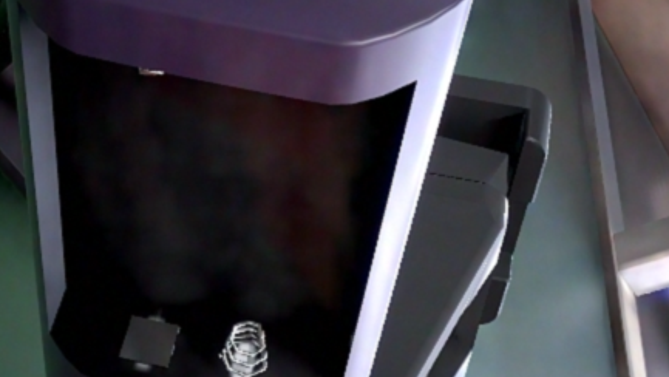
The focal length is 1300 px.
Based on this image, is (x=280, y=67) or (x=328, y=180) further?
(x=328, y=180)

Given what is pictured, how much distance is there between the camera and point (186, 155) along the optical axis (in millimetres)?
136

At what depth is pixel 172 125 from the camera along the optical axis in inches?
5.23

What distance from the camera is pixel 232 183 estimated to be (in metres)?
0.139

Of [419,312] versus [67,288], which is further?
[419,312]

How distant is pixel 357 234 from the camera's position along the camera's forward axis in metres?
0.142

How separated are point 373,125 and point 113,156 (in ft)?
0.097

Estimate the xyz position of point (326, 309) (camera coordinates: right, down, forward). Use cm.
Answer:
(-0.1, 1.4, 15.4)

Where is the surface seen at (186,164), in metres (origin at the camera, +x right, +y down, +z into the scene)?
(-0.016, -0.003, 0.137)

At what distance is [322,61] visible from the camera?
105 millimetres

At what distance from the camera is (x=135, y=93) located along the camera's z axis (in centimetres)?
13.0

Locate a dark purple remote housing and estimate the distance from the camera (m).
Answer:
(173, 200), 0.143 m

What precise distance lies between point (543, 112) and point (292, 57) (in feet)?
0.503

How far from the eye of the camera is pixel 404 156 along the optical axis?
0.121 m

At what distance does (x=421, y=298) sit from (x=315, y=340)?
0.071 metres

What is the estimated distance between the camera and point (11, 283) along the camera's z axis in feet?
1.454

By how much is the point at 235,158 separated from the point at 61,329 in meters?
0.037

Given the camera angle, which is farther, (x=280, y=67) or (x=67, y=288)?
(x=67, y=288)
